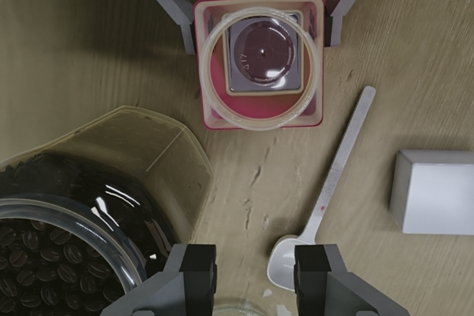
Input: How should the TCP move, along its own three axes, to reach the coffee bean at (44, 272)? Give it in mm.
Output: left 95, down 25 and forward 24
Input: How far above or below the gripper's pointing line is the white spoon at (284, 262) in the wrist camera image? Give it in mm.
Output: down 109
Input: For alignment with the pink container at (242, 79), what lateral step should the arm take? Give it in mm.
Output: left 10
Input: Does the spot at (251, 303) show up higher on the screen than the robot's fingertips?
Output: no
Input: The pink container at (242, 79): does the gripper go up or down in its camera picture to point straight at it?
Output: up
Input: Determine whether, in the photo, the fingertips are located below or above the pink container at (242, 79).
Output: below
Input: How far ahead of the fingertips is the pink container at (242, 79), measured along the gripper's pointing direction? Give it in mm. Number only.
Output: 148
